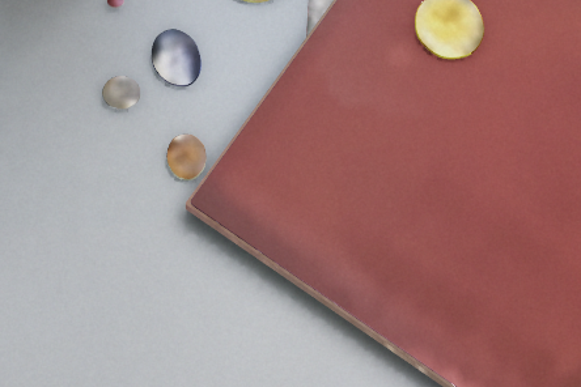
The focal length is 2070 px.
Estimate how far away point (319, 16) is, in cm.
133.6
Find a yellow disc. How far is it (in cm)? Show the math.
Location: (445, 33)
Endpoints: (415, 25), (483, 25)
Apparent size = 483 - 415 = 68 px
Real size ≈ 4.4 cm
Depth = focal length × real size / apparent size = 2070 × 4.4 / 68 = 133.9 cm
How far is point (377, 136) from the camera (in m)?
1.301
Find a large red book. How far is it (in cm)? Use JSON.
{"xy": [410, 177], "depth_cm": 129.6}
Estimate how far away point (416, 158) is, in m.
1.300
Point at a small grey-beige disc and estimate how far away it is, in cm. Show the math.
Location: (126, 97)
Endpoints: (102, 92), (140, 92)
Apparent size = 140 - 102 = 38 px
Real size ≈ 2.4 cm
Depth = focal length × real size / apparent size = 2070 × 2.4 / 38 = 130.7 cm
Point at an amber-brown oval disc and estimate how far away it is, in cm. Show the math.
Location: (190, 157)
Endpoints: (186, 133), (186, 180)
Apparent size = 180 - 133 = 47 px
Real size ≈ 3.0 cm
Depth = focal length × real size / apparent size = 2070 × 3.0 / 47 = 132.1 cm
